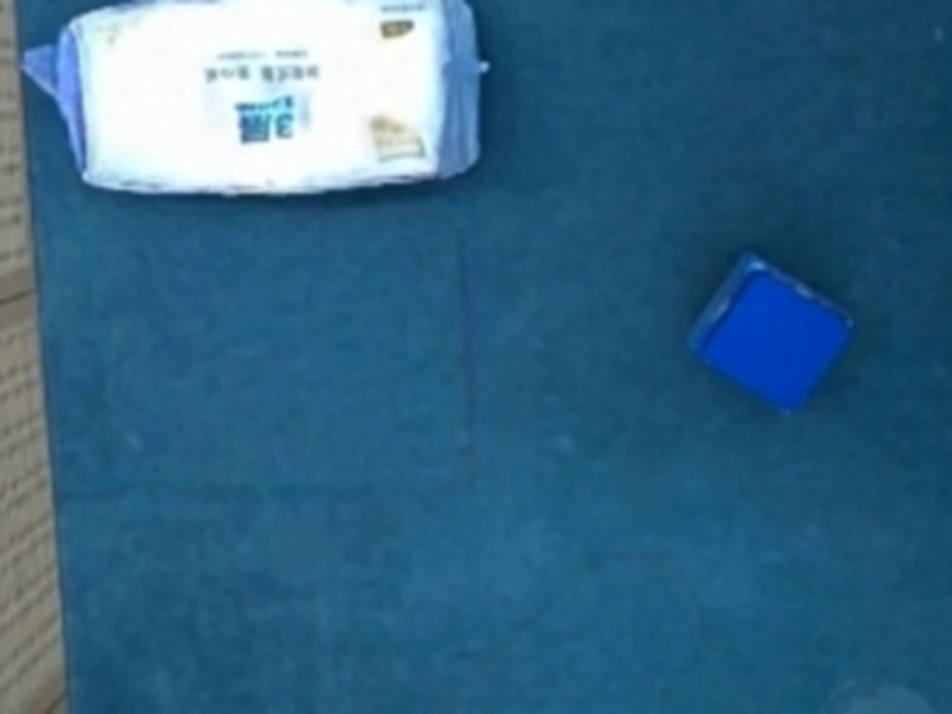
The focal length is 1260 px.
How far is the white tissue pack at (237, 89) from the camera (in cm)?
71.8
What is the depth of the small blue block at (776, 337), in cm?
68.3
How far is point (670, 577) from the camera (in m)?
0.75
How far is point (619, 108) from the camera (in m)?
0.73
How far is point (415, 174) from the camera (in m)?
0.67
